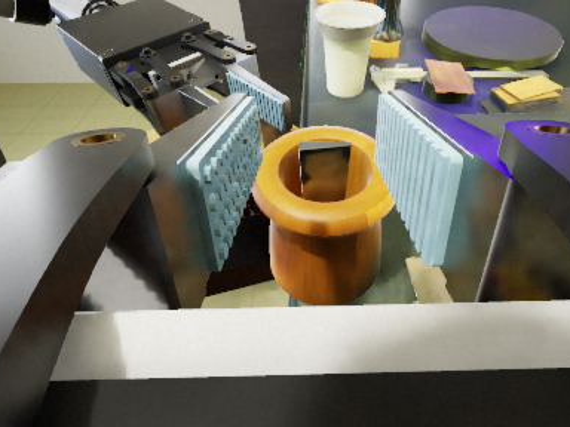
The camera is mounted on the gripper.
(1) left/right distance from the fingertips to the white cup near (355,31)
Report lengths in centimetres. Use a full sentence.
Solution: The left-right offset of the white cup near (355,31) with respect to the end effector is 4.4 cm right.
(2) Which direction along the image's vertical axis must the gripper shift to point at the white cup near (355,31)? Use a full sentence.
Solution: To point right at the white cup near (355,31), the image-frame shift for the gripper is up.
(3) Is the caliper near (386,74) right of the gripper or left of it? Use a full sentence.
Solution: To center on the caliper near (386,74), the arm must translate right.
(4) left/right distance from the fingertips to the point at (526,103)
Report lengths in centimetres. Use a full sentence.
Solution: The off-center distance of the point at (526,103) from the gripper centerline is 24.5 cm right.
(5) Hey, is the hand aimed at the point at (315,120) to within about 3 cm?
Solution: no
